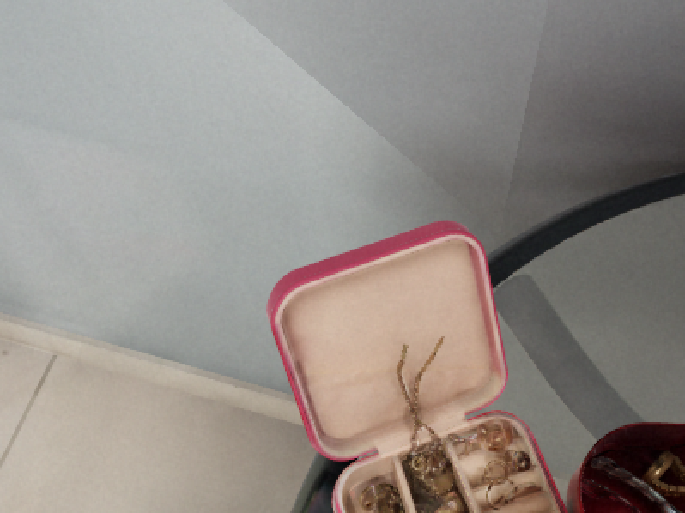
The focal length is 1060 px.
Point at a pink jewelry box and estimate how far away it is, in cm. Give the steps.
Position in the image: (371, 383)
Edge pixels: (310, 442), (507, 378)
Size in pixels = √((507 - 310)² + (442 - 378)²) = 207 px
Actual size ≈ 11.0 cm
Depth = focal length × actual size / size in pixels = 1060 × 11.0 / 207 = 56.3 cm
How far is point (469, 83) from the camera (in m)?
0.71
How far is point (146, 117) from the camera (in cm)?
86.7
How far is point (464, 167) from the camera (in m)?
0.80
